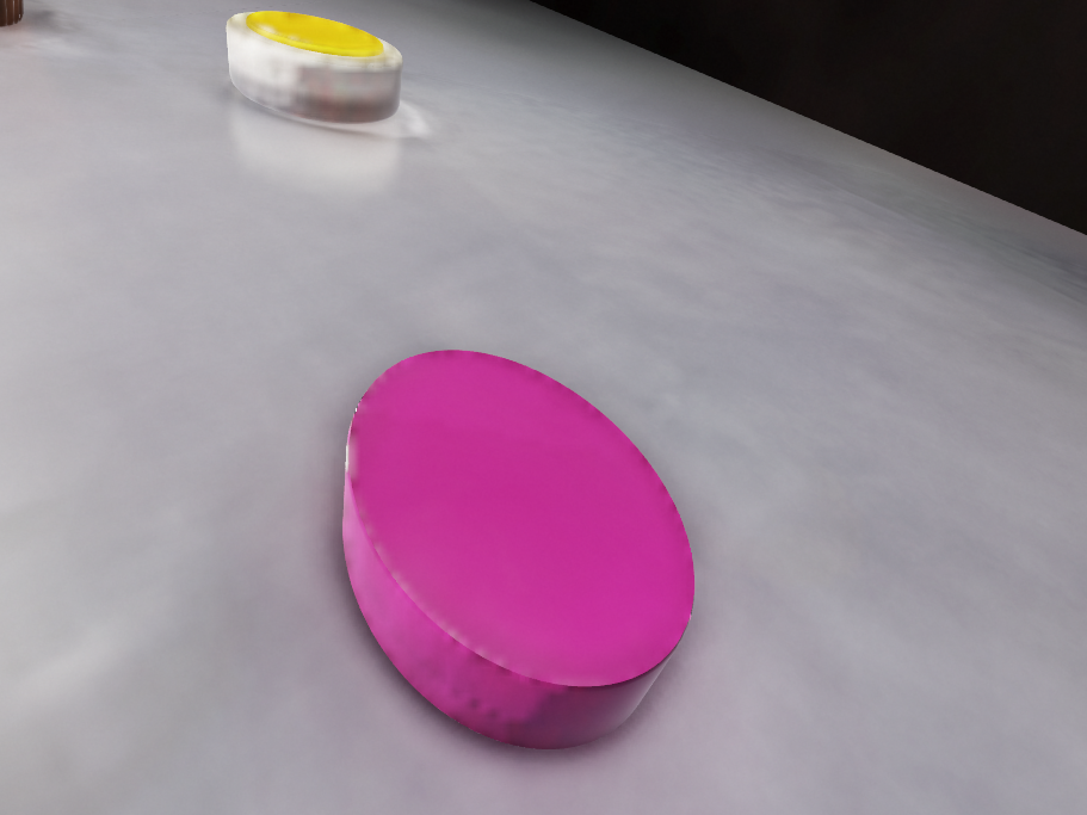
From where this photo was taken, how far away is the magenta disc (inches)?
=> 2.9 inches
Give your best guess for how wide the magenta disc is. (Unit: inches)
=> 1.8 inches
